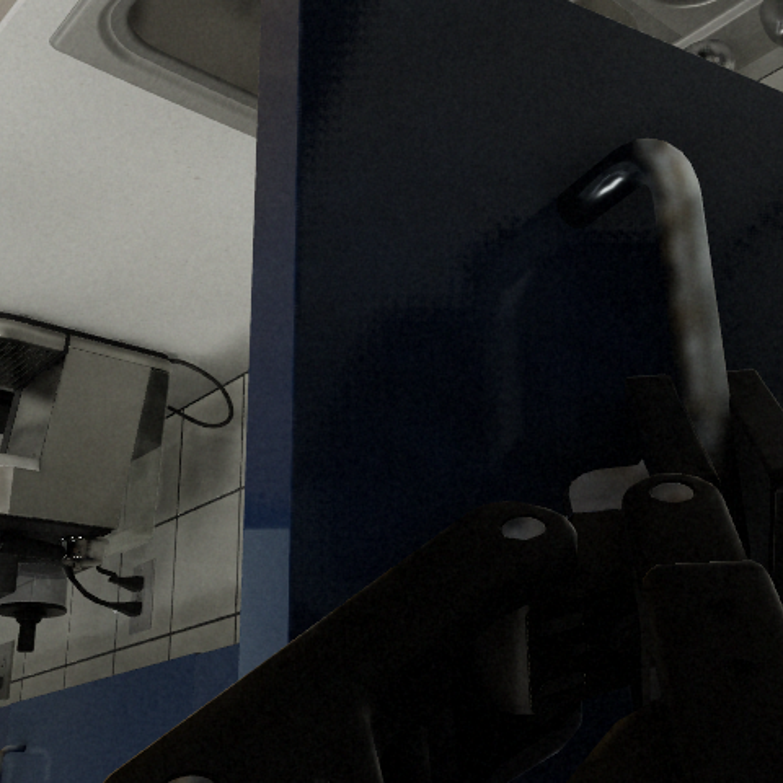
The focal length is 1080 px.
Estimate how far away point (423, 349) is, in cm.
16.5
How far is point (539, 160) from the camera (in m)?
0.193
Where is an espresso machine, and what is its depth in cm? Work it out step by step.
Location: (105, 416)
Opposite edges: (78, 534), (119, 342)
Span in the image = sqrt((119 - 78)^2 + (534 - 342)^2) = 196 px
True span ≈ 30.5 cm
Depth = focal length * true span / span in the image = 1080 * 30.5 / 196 = 168.1 cm
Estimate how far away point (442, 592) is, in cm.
10.7
